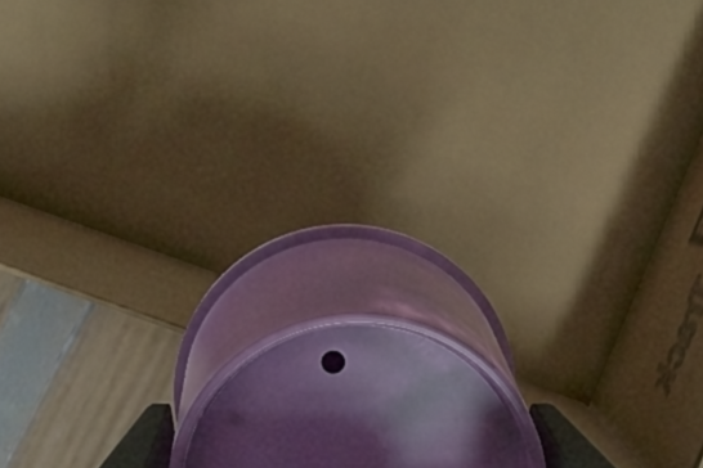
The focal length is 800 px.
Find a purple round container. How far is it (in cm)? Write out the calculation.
Position in the image: (328, 397)
Edge pixels: (172, 448), (542, 448)
Size in the image = 542 - 172 = 370 px
True size ≈ 4.7 cm
Distance from the camera = focal length · true size / size in the image = 800 · 4.7 / 370 = 10.2 cm
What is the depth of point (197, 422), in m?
0.10
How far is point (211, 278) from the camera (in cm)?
21.8
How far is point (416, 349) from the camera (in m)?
0.10
